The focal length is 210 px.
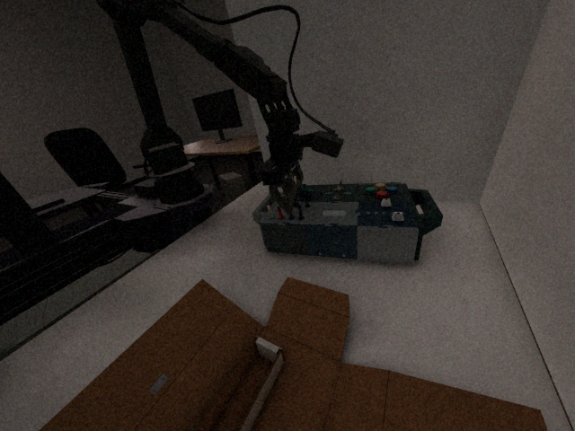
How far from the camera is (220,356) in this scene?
28.8 centimetres

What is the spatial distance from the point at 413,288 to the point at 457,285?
0.068 metres

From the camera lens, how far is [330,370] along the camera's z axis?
266 millimetres

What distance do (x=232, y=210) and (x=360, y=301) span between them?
0.526 m

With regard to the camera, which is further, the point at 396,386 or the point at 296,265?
the point at 296,265

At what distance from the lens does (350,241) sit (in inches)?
16.02

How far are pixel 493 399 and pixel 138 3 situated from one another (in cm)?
65.6

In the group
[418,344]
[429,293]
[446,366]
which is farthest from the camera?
[429,293]

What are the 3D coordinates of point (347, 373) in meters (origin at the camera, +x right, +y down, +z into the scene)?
(0.073, 0.193, 0.256)

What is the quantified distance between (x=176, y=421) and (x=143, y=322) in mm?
203

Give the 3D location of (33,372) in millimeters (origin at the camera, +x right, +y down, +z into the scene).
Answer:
(-402, 248, 331)

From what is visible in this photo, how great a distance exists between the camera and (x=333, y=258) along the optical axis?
44.6 cm

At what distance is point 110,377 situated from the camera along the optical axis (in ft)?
0.798

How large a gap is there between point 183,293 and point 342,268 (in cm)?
32.7

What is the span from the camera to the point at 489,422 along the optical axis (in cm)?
15.9

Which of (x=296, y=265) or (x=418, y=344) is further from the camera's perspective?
(x=296, y=265)

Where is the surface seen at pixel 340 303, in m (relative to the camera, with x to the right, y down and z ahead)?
(0.077, 0.129, 0.308)

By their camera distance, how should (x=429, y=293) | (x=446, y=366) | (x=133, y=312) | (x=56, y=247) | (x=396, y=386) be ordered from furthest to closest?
(x=56, y=247), (x=133, y=312), (x=429, y=293), (x=446, y=366), (x=396, y=386)

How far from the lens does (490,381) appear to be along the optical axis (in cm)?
23.5

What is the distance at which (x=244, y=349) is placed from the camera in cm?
30.2

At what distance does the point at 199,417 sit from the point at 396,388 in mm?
224

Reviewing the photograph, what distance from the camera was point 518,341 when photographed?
263 millimetres

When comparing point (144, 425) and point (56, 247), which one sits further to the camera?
point (56, 247)
